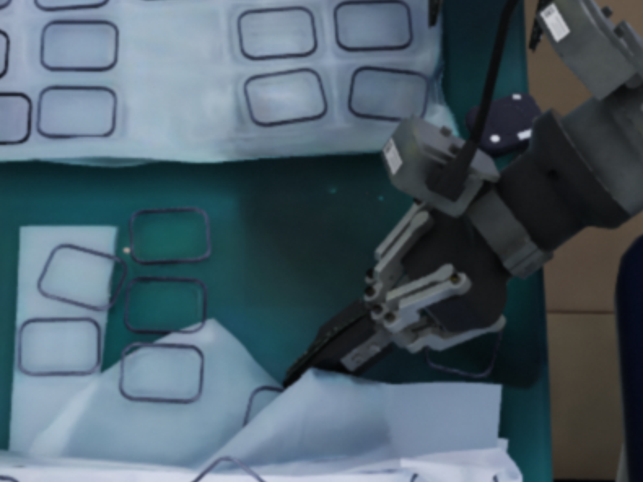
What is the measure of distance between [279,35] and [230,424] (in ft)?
0.833

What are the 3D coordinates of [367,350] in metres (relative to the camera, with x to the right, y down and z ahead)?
(0.023, 0.056, 1.597)

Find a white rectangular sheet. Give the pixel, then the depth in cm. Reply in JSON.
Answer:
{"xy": [170, 48], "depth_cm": 174.9}

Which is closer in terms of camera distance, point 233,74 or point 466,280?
point 466,280

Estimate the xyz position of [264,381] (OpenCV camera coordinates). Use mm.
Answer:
(-30, 74, 1633)

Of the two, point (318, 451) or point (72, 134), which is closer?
point (318, 451)

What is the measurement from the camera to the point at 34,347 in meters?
1.642

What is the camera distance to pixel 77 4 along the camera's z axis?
1767 mm

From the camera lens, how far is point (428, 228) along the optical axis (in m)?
1.608

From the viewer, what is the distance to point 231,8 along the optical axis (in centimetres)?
176.7

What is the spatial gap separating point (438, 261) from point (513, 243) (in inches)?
1.71

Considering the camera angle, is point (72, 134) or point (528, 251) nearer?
point (528, 251)

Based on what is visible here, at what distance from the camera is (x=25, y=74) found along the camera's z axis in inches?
68.36

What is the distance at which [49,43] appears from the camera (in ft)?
5.741

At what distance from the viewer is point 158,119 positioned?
5.639 ft

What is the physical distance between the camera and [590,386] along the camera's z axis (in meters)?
2.381

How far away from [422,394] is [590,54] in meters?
0.204

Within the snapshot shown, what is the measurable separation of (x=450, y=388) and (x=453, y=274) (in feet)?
0.249

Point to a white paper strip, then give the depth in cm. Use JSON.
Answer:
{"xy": [26, 398], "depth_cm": 162.4}
